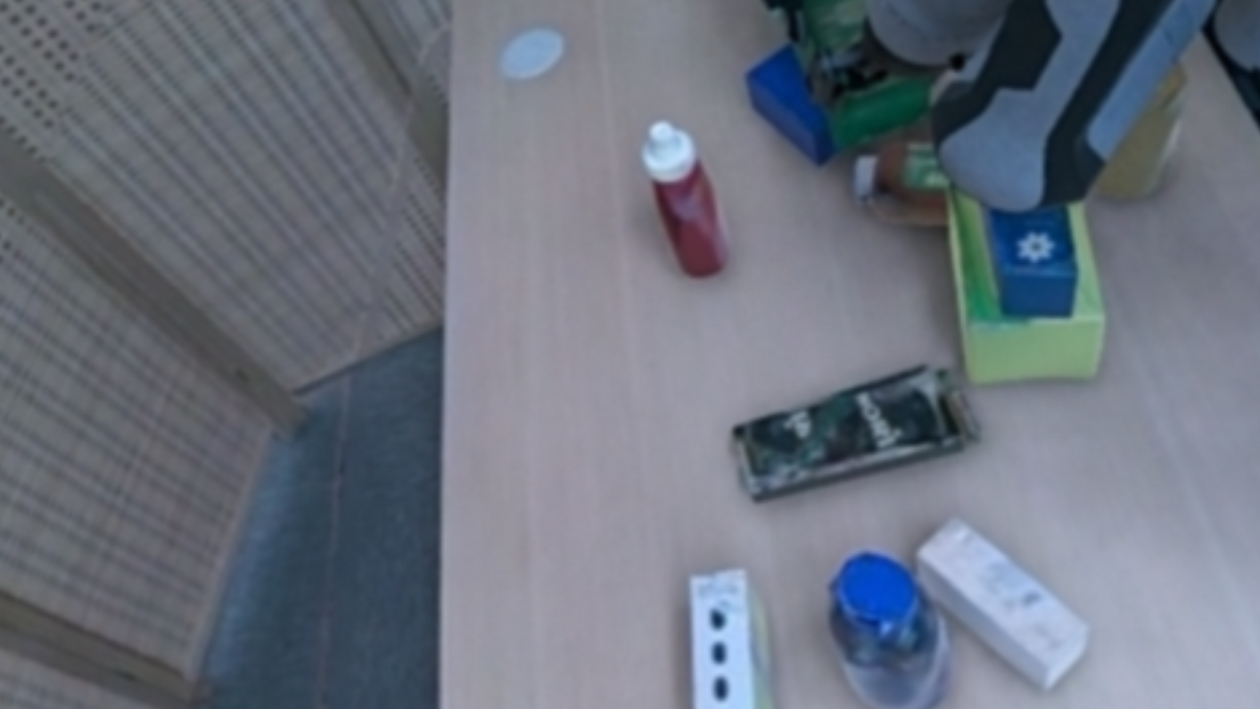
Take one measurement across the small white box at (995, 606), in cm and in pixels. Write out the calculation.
Real size ≈ 5.1 cm
Edges: (975, 631), (1024, 572)
Size in the image = sqrt((1024 - 975)^2 + (631 - 572)^2) = 77 px
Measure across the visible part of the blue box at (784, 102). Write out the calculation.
Real size ≈ 11.0 cm
Edges: (764, 61), (816, 165)
Size in the image = sqrt((816 - 764)^2 + (165 - 61)^2) = 116 px
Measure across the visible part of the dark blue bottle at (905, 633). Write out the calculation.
Real size ≈ 6.5 cm
Edges: (840, 660), (943, 618)
Size in the image = sqrt((943 - 840)^2 + (660 - 618)^2) = 111 px
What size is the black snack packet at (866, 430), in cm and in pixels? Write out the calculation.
Real size ≈ 17.6 cm
Edges: (741, 468), (967, 400)
Size in the image = sqrt((967 - 741)^2 + (468 - 400)^2) = 236 px
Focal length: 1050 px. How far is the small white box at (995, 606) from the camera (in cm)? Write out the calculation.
Distance from the camera = focal length * real size / size in the image = 1050 * 5.1 / 77 = 69.5 cm
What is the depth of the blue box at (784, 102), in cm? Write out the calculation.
Distance from the camera = focal length * real size / size in the image = 1050 * 11.0 / 116 = 99.6 cm
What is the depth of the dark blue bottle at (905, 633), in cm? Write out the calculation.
Distance from the camera = focal length * real size / size in the image = 1050 * 6.5 / 111 = 61.5 cm
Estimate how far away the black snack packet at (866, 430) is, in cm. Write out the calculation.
Distance from the camera = focal length * real size / size in the image = 1050 * 17.6 / 236 = 78.3 cm
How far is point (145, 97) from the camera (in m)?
1.377
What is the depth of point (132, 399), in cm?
158.1
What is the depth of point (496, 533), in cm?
87.0
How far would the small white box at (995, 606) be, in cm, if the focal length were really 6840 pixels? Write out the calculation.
Distance from the camera = focal length * real size / size in the image = 6840 * 5.1 / 77 = 453.0 cm
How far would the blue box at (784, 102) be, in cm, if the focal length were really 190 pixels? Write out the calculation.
Distance from the camera = focal length * real size / size in the image = 190 * 11.0 / 116 = 18.0 cm
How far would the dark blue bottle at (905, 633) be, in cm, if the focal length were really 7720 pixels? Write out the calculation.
Distance from the camera = focal length * real size / size in the image = 7720 * 6.5 / 111 = 452.1 cm
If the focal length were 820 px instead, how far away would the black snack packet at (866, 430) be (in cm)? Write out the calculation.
Distance from the camera = focal length * real size / size in the image = 820 * 17.6 / 236 = 61.2 cm
